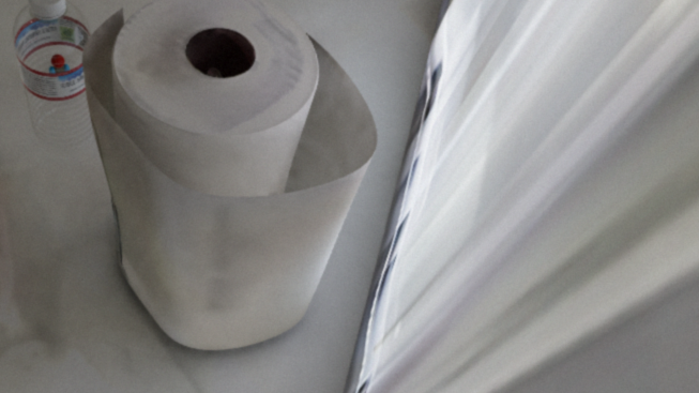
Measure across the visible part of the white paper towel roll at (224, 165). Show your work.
Real size ≈ 18.0 cm
Endpoints: (109, 187), (376, 137)
Size in the image = sqrt((376 - 109)^2 + (187 - 137)^2) = 272 px
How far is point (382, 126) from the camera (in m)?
0.79
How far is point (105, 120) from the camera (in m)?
0.42
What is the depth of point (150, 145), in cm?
43.5
